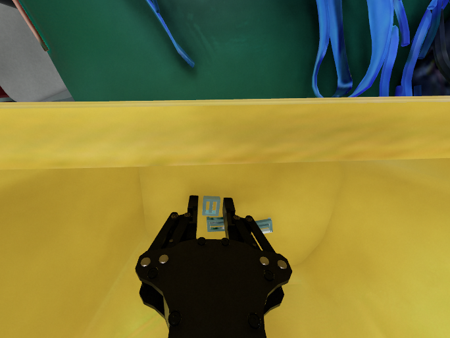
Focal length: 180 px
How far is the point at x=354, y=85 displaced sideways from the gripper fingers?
To be in line with the point at x=354, y=85, the fingertips should slide 4.6 inches right.
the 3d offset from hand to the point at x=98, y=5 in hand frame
Along the gripper's own axes, the point at x=98, y=5 is offset from the fingertips by 3.1 inches left, 6.2 inches up and 0.6 inches forward.
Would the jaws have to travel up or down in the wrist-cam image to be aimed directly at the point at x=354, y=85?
In the camera picture, the jaws need to travel toward the point at x=354, y=85 by going up.
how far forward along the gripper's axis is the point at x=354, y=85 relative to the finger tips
For the fingertips to be even with the point at x=354, y=85, the arm must advance 0.5 inches.
